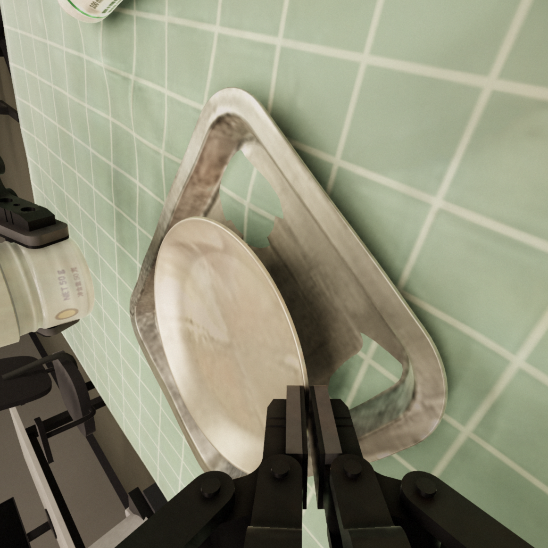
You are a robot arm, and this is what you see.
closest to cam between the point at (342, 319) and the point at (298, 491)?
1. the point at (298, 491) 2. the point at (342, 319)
1.
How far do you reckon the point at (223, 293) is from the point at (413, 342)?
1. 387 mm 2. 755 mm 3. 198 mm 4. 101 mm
4.
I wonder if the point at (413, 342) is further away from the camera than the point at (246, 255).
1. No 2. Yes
1.
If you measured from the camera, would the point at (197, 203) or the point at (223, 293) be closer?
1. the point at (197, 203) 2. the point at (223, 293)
2.
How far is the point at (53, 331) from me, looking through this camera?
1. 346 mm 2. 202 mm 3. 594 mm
2.
